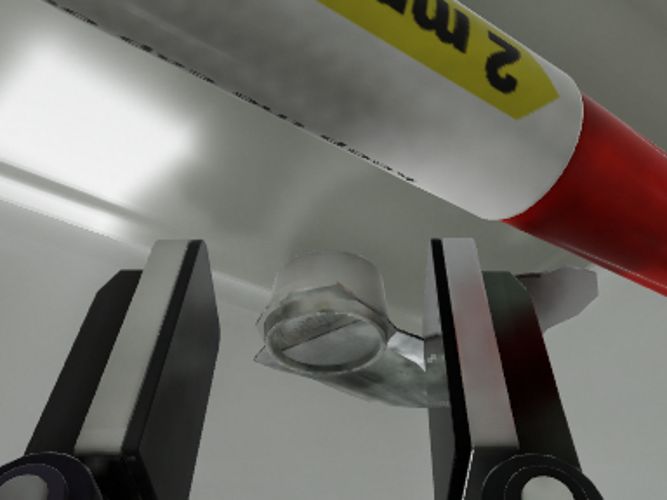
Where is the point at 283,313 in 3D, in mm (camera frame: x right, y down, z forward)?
(-7, 9, 98)

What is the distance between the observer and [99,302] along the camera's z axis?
0.089 m

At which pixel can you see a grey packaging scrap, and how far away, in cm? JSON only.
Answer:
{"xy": [316, 290], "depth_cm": 9.6}

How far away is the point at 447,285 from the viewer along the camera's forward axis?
0.084 m

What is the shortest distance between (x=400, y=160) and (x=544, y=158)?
0.048ft

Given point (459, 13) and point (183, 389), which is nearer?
point (459, 13)

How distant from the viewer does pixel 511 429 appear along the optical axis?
0.067 meters

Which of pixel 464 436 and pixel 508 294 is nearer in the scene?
pixel 464 436

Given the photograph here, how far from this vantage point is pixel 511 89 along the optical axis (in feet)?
0.204

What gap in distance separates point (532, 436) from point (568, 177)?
0.092 ft

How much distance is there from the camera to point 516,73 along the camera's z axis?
63 millimetres

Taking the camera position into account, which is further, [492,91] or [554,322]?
[554,322]

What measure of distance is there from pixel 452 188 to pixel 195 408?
4.7cm

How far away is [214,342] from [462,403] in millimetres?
46

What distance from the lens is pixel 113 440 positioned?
0.067 m

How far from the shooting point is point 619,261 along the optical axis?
7.8cm

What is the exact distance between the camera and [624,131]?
0.072 metres

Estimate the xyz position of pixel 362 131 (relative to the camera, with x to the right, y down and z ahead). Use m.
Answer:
(0.003, -0.011, 0.061)
